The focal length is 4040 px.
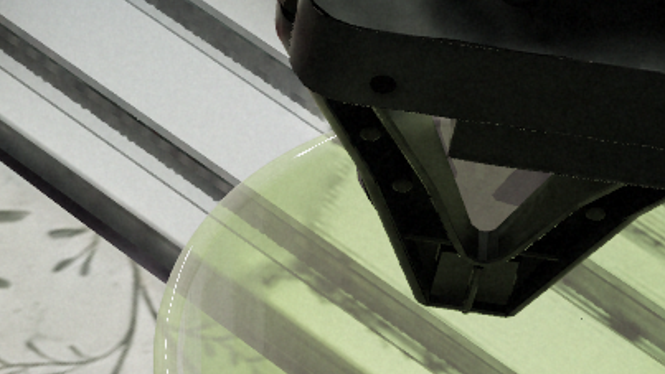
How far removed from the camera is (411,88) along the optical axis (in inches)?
17.42

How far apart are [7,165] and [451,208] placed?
12.42 inches

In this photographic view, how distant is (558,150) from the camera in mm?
450

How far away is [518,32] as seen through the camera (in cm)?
43.9

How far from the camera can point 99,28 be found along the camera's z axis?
83.2 cm

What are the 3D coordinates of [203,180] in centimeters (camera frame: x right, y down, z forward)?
(-2.6, -0.1, 81.2)

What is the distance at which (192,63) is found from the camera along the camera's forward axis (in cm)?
82.3

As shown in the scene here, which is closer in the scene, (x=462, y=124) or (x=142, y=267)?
(x=462, y=124)

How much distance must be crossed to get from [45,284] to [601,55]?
1.175ft

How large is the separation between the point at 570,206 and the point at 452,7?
8.1 centimetres

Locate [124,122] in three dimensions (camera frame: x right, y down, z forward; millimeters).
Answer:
(-42, -13, 824)

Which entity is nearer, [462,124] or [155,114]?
[462,124]

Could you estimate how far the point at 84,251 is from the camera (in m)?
0.79

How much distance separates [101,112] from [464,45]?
15.53 inches

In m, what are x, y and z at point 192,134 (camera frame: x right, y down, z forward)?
(-0.028, -0.011, 0.810)

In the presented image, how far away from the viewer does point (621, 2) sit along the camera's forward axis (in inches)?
17.47

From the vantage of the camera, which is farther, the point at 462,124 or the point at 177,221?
the point at 177,221

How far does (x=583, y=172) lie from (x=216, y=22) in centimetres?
38.6

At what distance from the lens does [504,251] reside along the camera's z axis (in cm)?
52.8

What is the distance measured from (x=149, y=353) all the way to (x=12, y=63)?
0.305 feet

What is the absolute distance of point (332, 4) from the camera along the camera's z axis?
1.434 feet
